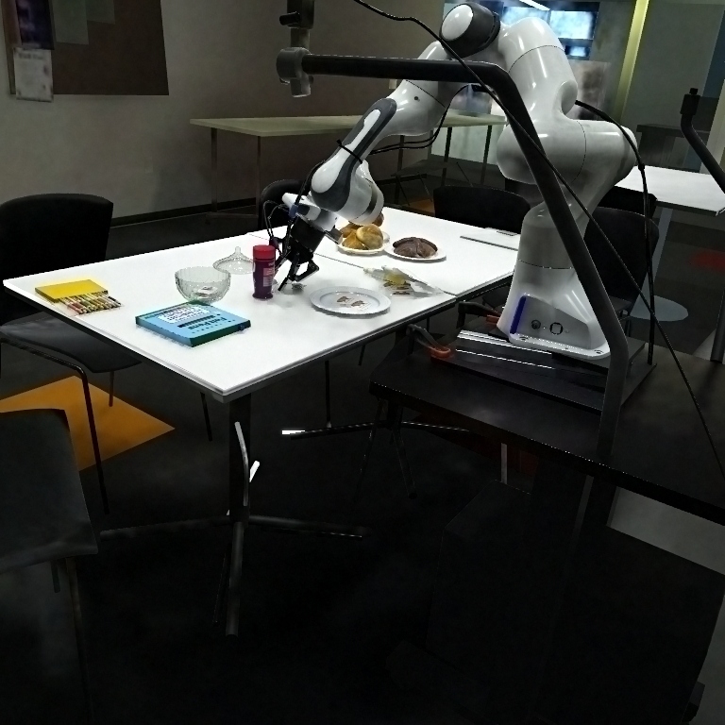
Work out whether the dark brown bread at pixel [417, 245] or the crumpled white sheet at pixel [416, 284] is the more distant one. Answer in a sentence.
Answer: Ranking the dark brown bread at pixel [417, 245] and the crumpled white sheet at pixel [416, 284] by depth, the farther comes out as the dark brown bread.
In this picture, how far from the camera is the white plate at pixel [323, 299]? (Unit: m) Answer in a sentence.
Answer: Relative to the camera, the white plate at pixel [323, 299] sits at a depth of 1.60 m.
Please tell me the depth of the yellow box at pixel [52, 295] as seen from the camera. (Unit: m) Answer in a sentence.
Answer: The z-distance from the camera to the yellow box at pixel [52, 295] is 1.46 m.
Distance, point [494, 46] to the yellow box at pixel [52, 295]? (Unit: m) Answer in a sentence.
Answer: The direct distance between point [494, 46] and the yellow box at pixel [52, 295] works out to 1.03 m.
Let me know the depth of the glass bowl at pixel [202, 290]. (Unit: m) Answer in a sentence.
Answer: The photo places the glass bowl at pixel [202, 290] at a depth of 1.48 m.
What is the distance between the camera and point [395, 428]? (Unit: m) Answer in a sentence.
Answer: Point [395, 428] is at a depth of 2.43 m.
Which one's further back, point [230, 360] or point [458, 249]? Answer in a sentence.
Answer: Between point [230, 360] and point [458, 249], the one lying at greater depth is point [458, 249].
